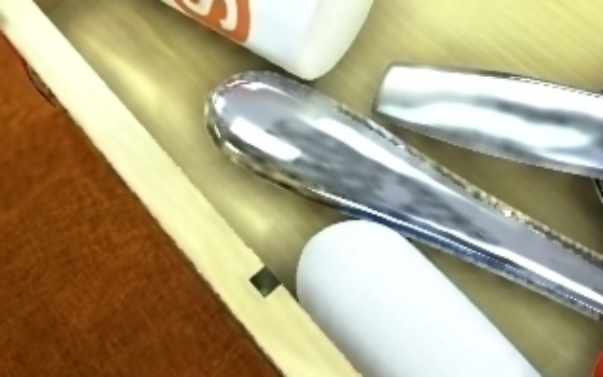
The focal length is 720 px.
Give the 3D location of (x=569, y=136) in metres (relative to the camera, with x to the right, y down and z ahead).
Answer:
(0.045, -0.009, 0.128)

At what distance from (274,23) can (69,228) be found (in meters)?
0.174

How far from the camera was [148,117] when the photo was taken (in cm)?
16.1

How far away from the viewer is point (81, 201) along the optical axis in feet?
0.927

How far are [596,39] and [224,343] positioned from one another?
6.35 inches

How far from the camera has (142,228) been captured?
0.907 ft

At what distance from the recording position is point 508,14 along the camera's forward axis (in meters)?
0.161

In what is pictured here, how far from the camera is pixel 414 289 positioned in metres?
0.127

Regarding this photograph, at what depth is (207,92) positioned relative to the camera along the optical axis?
16.1cm

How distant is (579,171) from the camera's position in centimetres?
12.7

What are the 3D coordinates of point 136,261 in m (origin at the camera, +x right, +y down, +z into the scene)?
(-0.064, 0.028, 0.272)

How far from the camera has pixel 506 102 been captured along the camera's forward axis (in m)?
0.136

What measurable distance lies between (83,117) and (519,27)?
0.095 m

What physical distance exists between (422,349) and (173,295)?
6.22 inches
